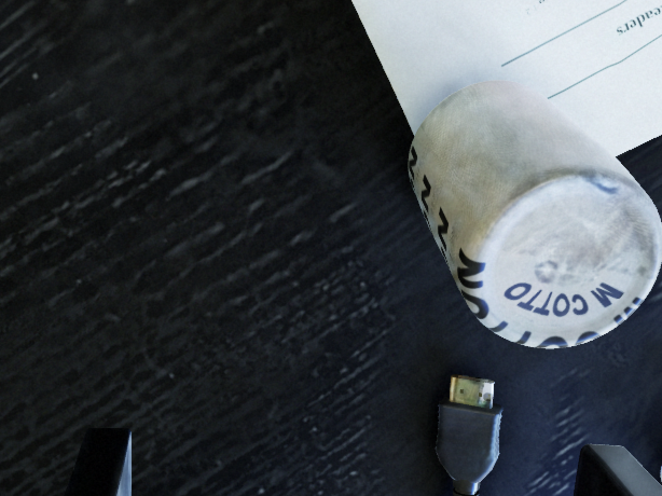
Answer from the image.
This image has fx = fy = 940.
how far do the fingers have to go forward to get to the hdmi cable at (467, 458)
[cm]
Only counting the approach direction, the hdmi cable at (467, 458) is forward of the fingertip plane by 13.2 cm.

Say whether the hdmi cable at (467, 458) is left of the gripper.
nope

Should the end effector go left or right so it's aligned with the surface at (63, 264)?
Relative to the gripper, the surface at (63, 264) is on the left.

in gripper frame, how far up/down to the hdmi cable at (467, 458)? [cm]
The up/down move of the end effector in its own frame that lines it up with the hdmi cable at (467, 458) is 6.1 cm down.

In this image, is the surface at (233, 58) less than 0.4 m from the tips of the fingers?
yep

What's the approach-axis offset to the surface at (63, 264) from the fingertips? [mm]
Looking down the gripper's axis, the fingertips are behind the surface at (63, 264) by 141 mm.

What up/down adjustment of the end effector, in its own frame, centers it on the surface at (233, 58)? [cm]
The up/down offset of the surface at (233, 58) from the tool axis, in the gripper's frame, is 6.9 cm up.

